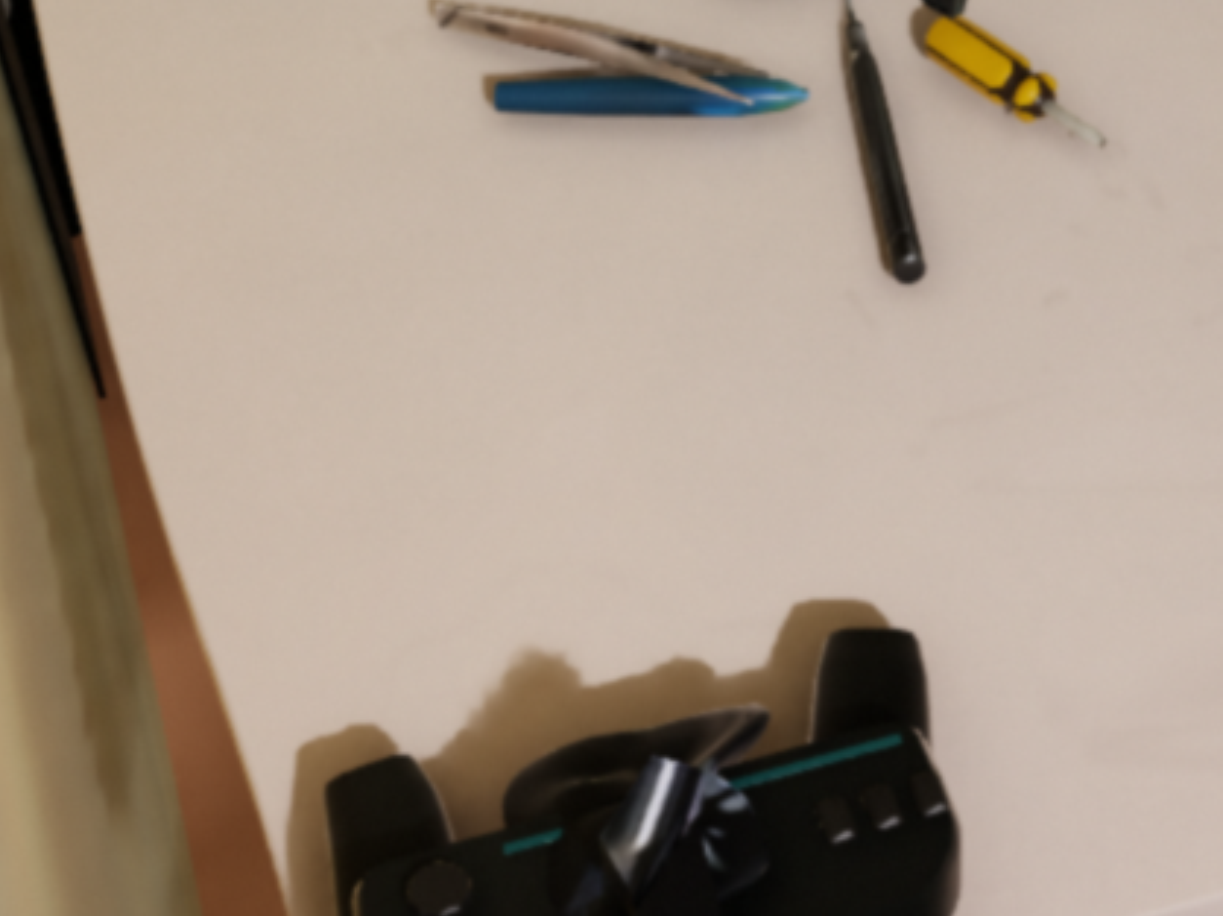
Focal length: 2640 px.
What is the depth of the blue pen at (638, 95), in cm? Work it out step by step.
Actual size: about 10.0 cm
Edges: (495, 95), (810, 95)
Size in the image = 810 - 495 = 315 px
Distance = focal length * actual size / size in the image = 2640 * 10.0 / 315 = 83.8 cm
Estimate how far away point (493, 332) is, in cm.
77.1
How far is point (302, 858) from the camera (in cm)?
63.7
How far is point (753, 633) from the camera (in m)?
0.684
